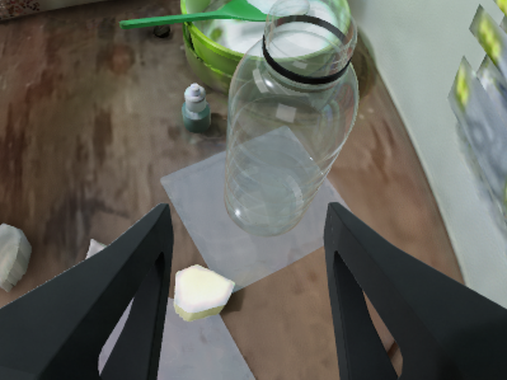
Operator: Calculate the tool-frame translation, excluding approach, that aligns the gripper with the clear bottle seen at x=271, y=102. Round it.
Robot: right by 0.01 metres; up by 0.01 metres
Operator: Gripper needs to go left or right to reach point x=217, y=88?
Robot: left
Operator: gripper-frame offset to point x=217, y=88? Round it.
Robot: left by 0.02 metres; down by 0.06 metres; forward by 0.24 metres
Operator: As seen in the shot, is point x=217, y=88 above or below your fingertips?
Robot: above
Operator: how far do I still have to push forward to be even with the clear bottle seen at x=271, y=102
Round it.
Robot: about 0.06 metres
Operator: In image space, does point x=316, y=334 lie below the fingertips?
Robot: yes
